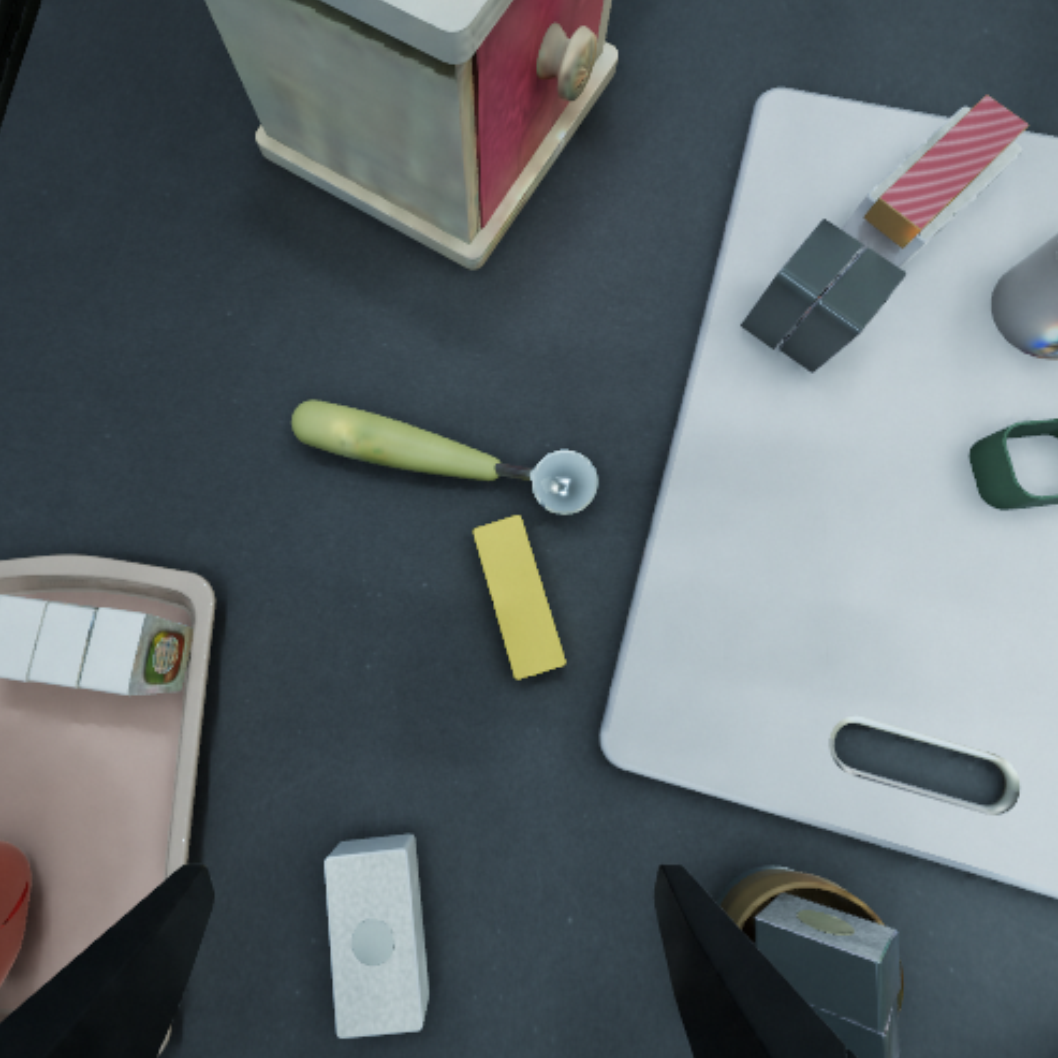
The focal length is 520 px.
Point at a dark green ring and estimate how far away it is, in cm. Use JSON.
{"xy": [996, 471], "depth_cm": 23.8}
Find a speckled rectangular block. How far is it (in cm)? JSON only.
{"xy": [383, 895], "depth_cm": 22.1}
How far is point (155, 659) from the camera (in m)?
0.23
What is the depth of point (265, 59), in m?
0.24
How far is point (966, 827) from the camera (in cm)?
22.8
